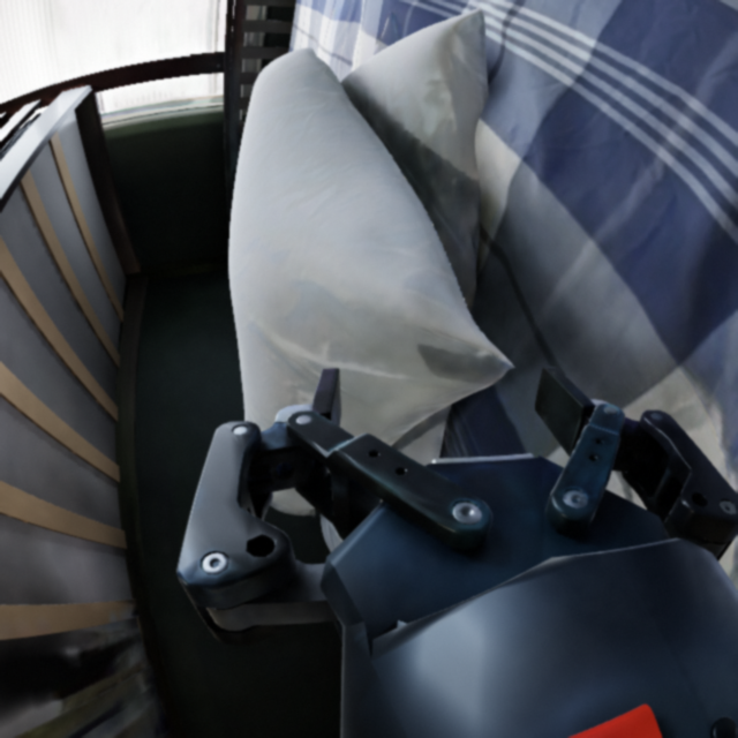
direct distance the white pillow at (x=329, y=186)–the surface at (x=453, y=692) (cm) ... 25.0
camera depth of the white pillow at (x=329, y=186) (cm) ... 22.5
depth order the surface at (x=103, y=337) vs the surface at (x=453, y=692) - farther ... surface at (x=103, y=337)
